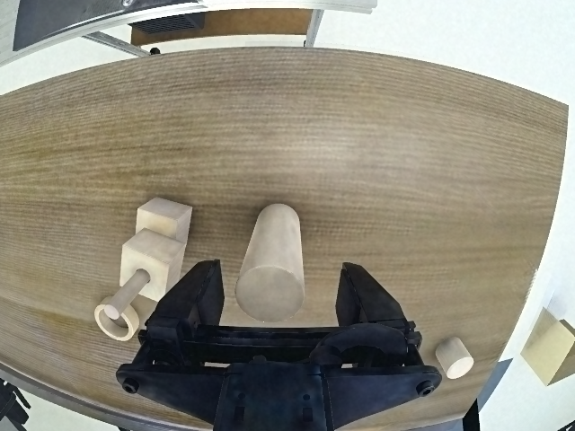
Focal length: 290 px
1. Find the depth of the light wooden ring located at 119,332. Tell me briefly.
About 229 millimeters.
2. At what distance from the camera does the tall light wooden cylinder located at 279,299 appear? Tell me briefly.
118 millimeters, roughly.
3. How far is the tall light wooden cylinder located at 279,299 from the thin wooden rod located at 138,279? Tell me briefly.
Roughly 81 millimeters in a straight line.
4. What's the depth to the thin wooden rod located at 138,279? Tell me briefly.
I'd estimate 142 millimeters.
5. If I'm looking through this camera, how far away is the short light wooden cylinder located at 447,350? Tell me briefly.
Maybe 227 millimeters.
